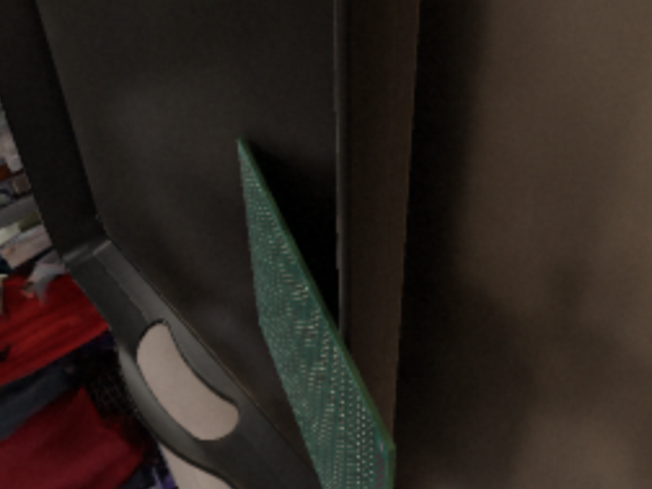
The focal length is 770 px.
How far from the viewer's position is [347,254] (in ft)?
0.503

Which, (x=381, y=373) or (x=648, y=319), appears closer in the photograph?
(x=648, y=319)

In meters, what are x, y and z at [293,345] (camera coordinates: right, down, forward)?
(-0.011, 0.029, 0.223)

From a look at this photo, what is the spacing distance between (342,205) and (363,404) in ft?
0.135

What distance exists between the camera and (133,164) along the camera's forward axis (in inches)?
13.21

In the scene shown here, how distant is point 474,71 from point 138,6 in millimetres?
145

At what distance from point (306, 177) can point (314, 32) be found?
0.043m

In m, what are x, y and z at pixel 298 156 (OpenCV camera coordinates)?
(-0.009, -0.023, 0.213)

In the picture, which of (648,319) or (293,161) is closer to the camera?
(648,319)

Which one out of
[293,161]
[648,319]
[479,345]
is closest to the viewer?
[648,319]

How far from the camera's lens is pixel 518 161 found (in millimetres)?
155

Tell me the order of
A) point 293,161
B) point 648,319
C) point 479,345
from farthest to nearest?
point 293,161 → point 479,345 → point 648,319

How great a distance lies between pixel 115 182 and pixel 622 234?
27.7cm

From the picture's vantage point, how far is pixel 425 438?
9.03 inches

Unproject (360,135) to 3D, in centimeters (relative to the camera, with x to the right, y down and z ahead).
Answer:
(0.5, -1.8, 14.1)

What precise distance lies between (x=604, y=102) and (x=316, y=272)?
113 mm

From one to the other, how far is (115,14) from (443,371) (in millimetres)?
173

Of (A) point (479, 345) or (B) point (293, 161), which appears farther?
(B) point (293, 161)

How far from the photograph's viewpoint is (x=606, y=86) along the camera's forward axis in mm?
133

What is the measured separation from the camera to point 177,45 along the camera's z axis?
0.246 meters

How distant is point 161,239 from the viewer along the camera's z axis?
34.8 cm

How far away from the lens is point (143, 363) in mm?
520

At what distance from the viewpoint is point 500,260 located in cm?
17.0
